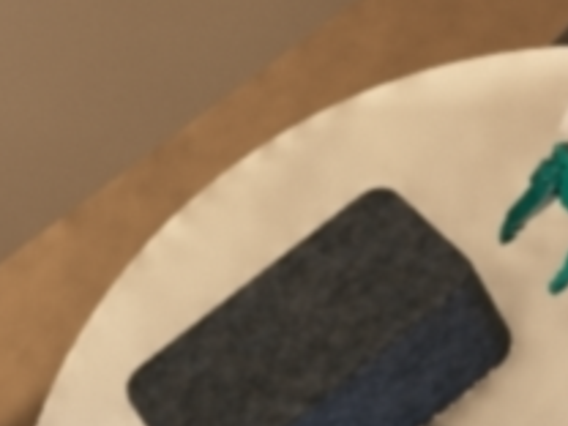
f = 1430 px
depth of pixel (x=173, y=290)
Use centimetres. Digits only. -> 114.3
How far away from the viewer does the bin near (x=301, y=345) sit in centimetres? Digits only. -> 94.9
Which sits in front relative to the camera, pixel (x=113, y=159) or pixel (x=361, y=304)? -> pixel (x=361, y=304)
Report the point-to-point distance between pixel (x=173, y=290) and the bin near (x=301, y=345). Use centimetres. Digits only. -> 22.0
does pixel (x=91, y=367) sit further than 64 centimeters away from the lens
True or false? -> True.
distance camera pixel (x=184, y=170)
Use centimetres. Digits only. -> 226.4
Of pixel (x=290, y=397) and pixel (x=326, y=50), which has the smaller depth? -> pixel (x=290, y=397)
